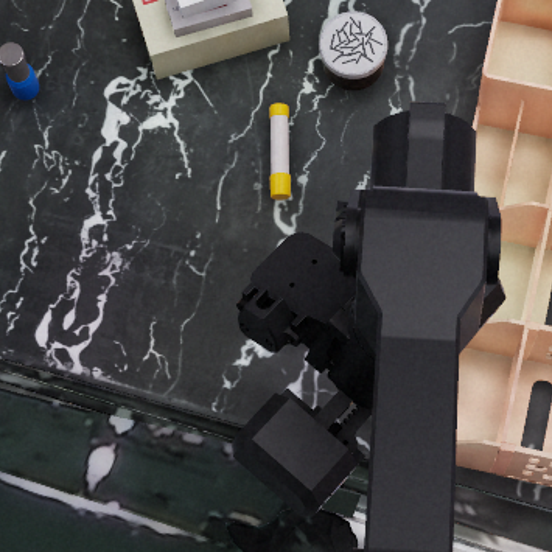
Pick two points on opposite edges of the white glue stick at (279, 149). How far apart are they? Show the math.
Physical span ≈ 7.1 cm
Edges: (279, 102), (280, 200)
Span in pixels = √((280 − 279)² + (200 − 102)²) = 98 px
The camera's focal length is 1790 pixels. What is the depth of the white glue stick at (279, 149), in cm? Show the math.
Distance from the camera = focal length × physical span / span in pixels = 1790 × 7.1 / 98 = 129.7 cm
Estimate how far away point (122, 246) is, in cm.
125.6
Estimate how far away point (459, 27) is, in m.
1.294
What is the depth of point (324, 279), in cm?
100.8
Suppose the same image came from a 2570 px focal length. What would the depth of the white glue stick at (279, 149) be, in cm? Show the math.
Distance from the camera = focal length × physical span / span in pixels = 2570 × 7.1 / 98 = 186.2 cm
